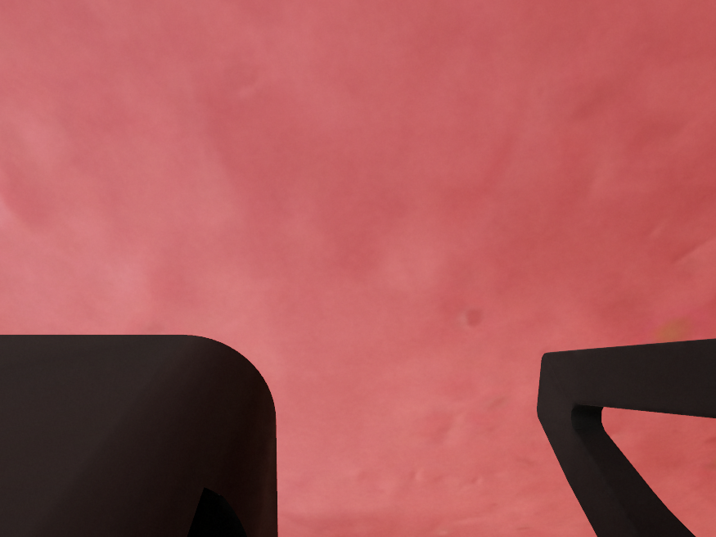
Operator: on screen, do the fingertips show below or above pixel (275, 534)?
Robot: Above.
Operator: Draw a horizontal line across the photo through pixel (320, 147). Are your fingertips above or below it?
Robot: Below.
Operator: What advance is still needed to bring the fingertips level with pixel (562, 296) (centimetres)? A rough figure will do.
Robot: Approx. 9 cm.
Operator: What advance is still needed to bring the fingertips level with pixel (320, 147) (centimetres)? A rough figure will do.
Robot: Approx. 6 cm.
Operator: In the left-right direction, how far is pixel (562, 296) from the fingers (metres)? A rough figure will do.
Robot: 0.09 m right.
